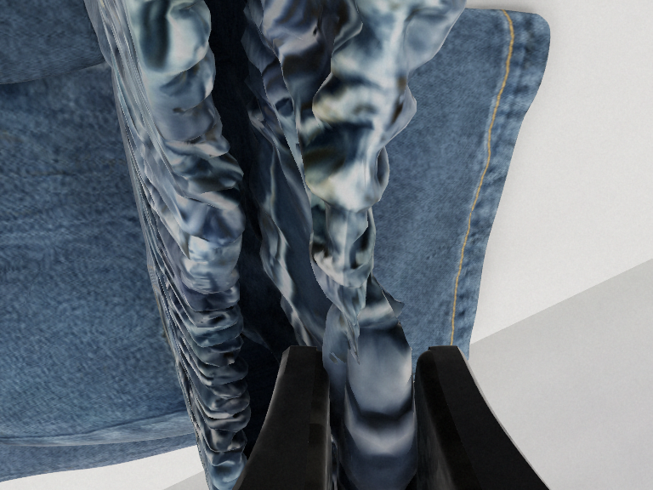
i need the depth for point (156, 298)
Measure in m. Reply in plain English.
It's 0.232 metres away.

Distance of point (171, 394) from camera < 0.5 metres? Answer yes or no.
yes

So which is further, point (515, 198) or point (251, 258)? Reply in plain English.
I'd go with point (515, 198).

